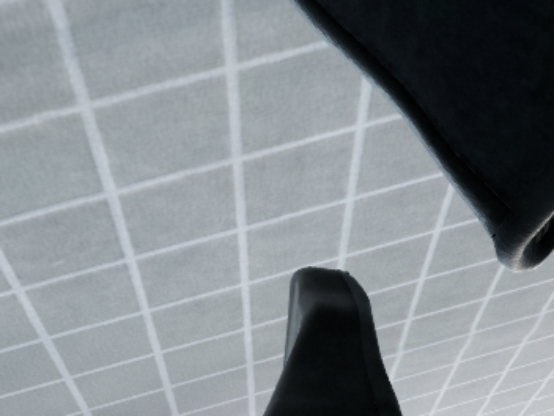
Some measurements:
whats closer to the camera point <43, 186> or point <441, 260>
A) point <43, 186>
B) point <441, 260>
A) point <43, 186>
whats closer to the camera point <455, 8> or point <307, 413>
A) point <455, 8>
B) point <307, 413>
B) point <307, 413>
whats closer to the camera point <73, 166> or point <35, 279>
A) point <73, 166>
B) point <35, 279>
A) point <73, 166>
Compute the norm of the vector from point <307, 413> to point <35, 279>.
A) 268 mm
B) 2295 mm
C) 1122 mm
D) 549 mm
A) 268 mm
Work out how far point <188, 383> is from the camera's viewpoint.
A) 703 mm
B) 478 mm
C) 326 mm
D) 1032 mm
B) 478 mm
How much is the distance from point <73, 166> to point <43, 186> in millimeters?
12 mm
What's the straight distance from point <188, 383> over to point <455, 8>?
A) 364 mm
B) 587 mm
C) 947 mm
D) 226 mm
A) 364 mm
